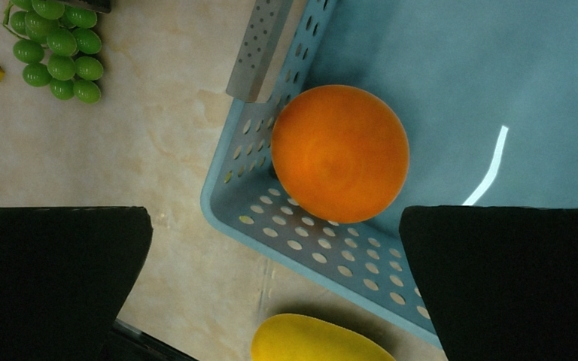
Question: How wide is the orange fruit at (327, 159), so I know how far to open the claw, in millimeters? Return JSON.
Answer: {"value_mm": 77}

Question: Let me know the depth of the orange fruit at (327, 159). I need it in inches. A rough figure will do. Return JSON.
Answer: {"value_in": 7}

